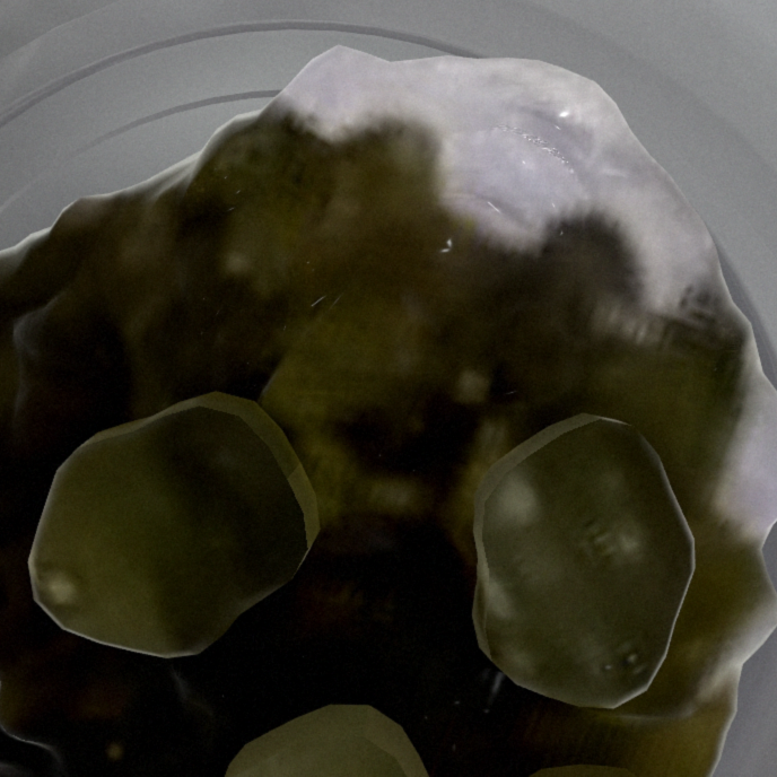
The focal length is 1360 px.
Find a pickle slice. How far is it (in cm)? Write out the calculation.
Position in the image: (164, 555)
Endpoints: (53, 619), (284, 433)
Apparent size = sqrt((284 - 53)^2 + (619 - 433)^2) = 297 px
Real size: about 2.9 cm
Depth = focal length * real size / apparent size = 1360 * 2.9 / 297 = 13.3 cm
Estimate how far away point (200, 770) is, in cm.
14.7
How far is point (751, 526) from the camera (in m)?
0.153
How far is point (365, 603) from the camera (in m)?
0.142
